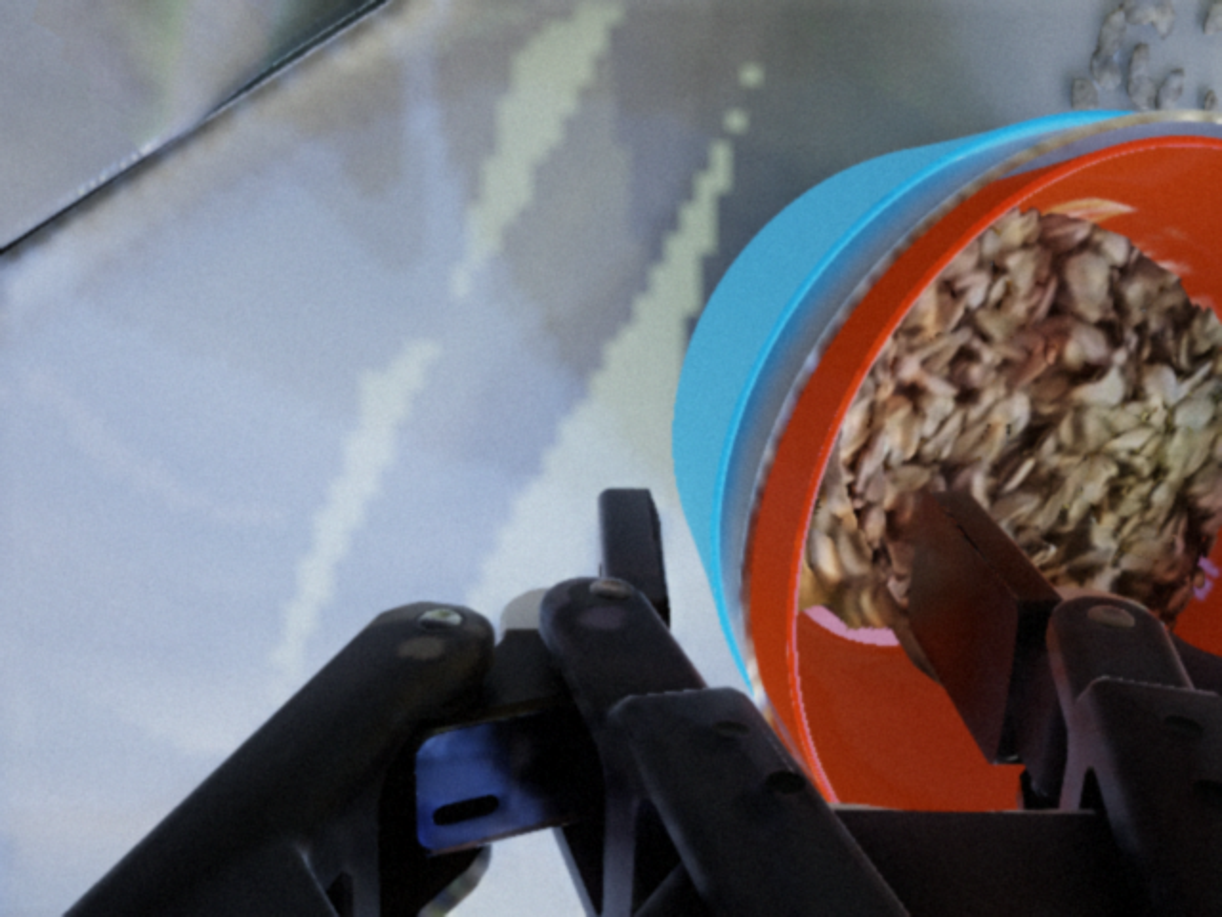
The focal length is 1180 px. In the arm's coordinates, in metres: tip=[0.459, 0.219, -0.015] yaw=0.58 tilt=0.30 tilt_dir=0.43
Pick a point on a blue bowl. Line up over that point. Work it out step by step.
Blue bowl: at (781, 256)
Going straight down, the gripper lands at: (733, 501)
Offset right in the picture ≈ 0.011 m
Offset up in the picture ≈ 0.036 m
Picture right, in the arm's axes = (cos(yaw), sin(yaw)) = (cos(0.58), sin(0.58)) = (0.836, 0.548)
Picture up, in the arm's axes = (-sin(yaw), cos(yaw)) = (-0.548, 0.836)
Move = offset right · picture right + offset up · picture up = 0.011 · (0.836, 0.548) + 0.036 · (-0.548, 0.836) = (-0.011, 0.036) m
Target = tip + move = (0.459, 0.219) + (-0.011, 0.036) = (0.448, 0.255) m
Distance to move = √((-0.011)² + 0.036²) = 0.038 m
Already lined up (within 0.02 m)? 0.038 ≥ 0.02, so no
